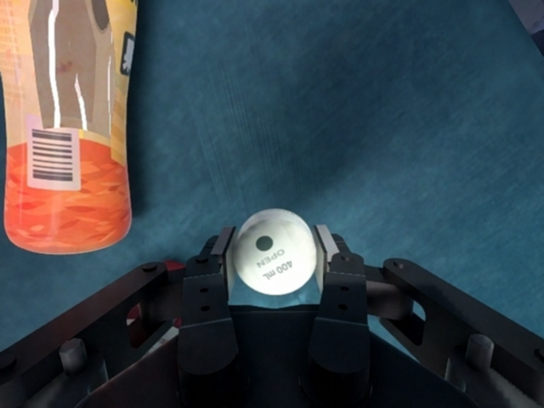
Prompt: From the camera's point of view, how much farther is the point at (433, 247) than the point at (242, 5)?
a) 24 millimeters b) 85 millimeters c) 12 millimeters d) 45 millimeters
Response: d) 45 millimeters

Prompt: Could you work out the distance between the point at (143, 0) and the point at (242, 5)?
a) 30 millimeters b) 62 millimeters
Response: b) 62 millimeters

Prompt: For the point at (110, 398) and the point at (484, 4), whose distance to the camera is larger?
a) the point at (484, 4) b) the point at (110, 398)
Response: a) the point at (484, 4)

